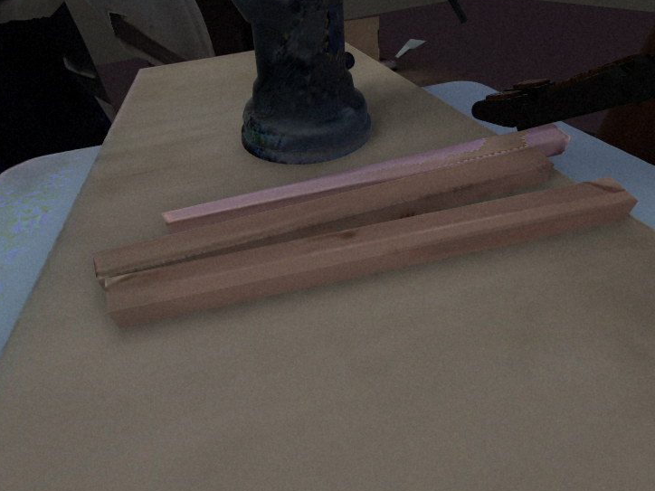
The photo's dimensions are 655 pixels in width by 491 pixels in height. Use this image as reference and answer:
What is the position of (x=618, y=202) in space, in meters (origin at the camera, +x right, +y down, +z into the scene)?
(0.151, -0.026, 0.191)

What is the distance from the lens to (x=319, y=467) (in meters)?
0.120

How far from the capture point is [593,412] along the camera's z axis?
0.133m

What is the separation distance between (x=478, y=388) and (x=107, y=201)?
0.819 ft

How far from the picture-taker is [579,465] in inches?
4.83

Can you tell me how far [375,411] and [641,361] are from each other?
0.104m

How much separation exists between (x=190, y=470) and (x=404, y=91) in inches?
13.99

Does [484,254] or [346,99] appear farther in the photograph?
[346,99]

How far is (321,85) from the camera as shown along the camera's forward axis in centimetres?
23.2

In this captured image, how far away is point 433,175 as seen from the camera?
21.2cm

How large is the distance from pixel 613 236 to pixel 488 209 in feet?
0.210

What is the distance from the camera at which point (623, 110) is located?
0.991 feet

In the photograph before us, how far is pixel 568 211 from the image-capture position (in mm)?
186

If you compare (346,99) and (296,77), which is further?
(346,99)

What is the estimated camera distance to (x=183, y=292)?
0.498ft

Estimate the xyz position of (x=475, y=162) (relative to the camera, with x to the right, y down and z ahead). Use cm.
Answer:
(9.4, -5.7, 22.1)

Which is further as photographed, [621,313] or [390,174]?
[390,174]
